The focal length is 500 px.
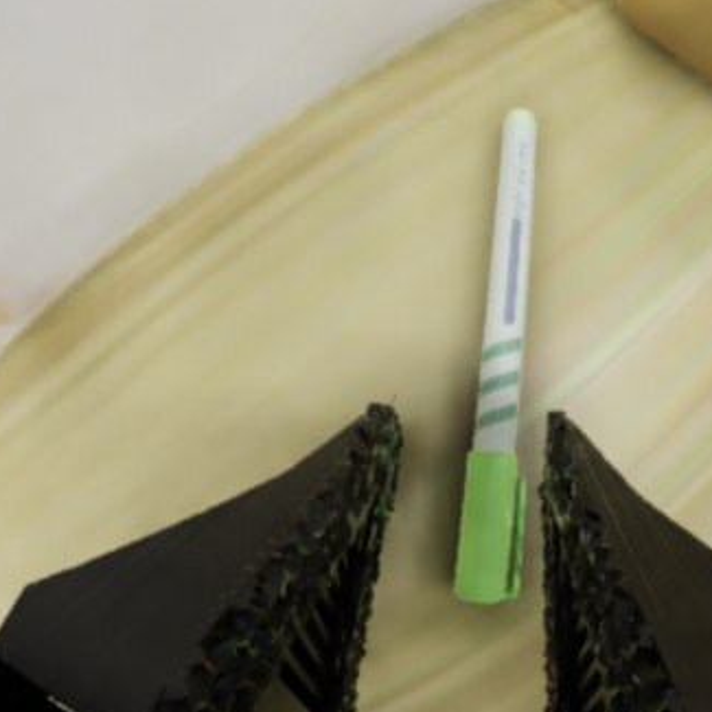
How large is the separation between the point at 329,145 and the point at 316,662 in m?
0.149

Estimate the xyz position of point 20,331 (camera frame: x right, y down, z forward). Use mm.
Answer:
(-144, 0, 183)

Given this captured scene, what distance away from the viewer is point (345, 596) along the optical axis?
0.083 metres

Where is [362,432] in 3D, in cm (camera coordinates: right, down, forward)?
(0.1, 1.3, 8.3)

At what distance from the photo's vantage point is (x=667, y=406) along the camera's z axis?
0.383 ft

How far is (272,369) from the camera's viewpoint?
0.489 ft

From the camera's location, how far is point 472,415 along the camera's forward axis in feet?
0.431

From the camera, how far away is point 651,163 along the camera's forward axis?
0.423ft

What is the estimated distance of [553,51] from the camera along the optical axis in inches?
5.74

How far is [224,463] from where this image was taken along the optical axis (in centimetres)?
14.8

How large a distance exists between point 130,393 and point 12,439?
0.233ft

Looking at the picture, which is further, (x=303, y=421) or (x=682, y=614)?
(x=303, y=421)

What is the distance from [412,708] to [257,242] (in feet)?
0.490

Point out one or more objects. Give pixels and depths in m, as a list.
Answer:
- green highlighter pen (507, 263): 0.125 m

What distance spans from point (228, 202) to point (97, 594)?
0.481ft

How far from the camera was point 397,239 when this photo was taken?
14.6 cm

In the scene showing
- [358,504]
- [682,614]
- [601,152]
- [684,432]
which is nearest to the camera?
[682,614]

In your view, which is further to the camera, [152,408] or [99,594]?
[152,408]
